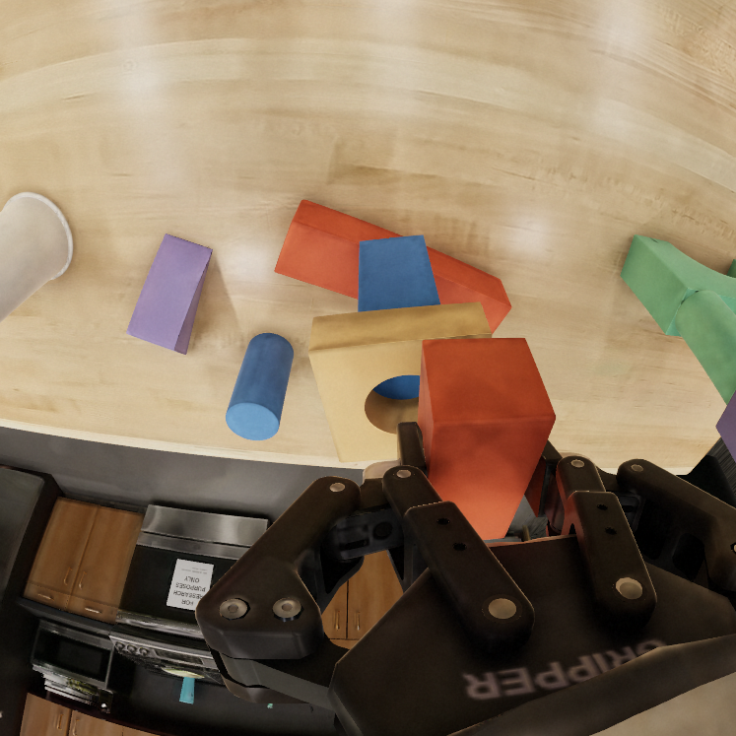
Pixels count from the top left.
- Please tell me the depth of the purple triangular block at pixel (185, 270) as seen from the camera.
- 283 millimeters
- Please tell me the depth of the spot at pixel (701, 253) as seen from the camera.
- 277 millimeters
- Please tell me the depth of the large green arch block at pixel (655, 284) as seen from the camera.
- 249 millimeters
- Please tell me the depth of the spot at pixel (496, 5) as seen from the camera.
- 182 millimeters
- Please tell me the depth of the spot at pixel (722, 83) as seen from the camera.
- 186 millimeters
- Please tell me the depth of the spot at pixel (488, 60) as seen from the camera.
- 206 millimeters
